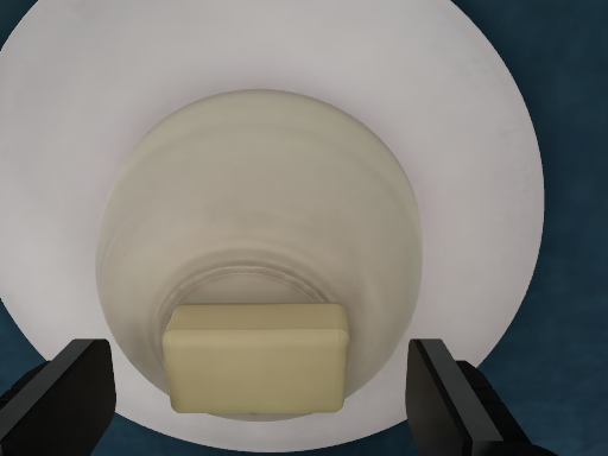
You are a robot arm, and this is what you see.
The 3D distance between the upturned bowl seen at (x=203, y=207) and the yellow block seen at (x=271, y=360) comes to 4.0cm.
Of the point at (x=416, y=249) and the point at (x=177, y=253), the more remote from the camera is the point at (x=416, y=249).
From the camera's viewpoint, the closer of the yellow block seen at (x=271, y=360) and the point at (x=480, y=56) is the yellow block seen at (x=271, y=360).
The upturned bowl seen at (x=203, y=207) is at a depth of 11.3cm.
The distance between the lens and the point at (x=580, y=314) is 19.5cm.
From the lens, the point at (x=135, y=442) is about 22.9cm away.
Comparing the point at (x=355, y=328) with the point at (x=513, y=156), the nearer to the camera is the point at (x=355, y=328).
